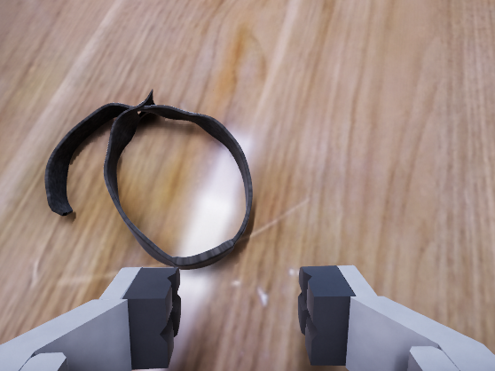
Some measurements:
Q1. How far must you still advance to be level with point column 192, row 98, in inches? No need to be exact. Number only.
A1. 4

Q2. Would the hand remain short of point column 377, row 264 following a 1.2 inches forward move along its axis?
A2. yes

Q3. What's the left-right and up-down distance between where the gripper is pointing and point column 192, row 98, in inches? No need to be exact. Number only. Count right and up as positive.
A3. (-1, 2)

Q4. How far does point column 377, row 264 sit to either side of the jaws, in inches? No need to be exact. Number only. Count right as positive.
A4. 2

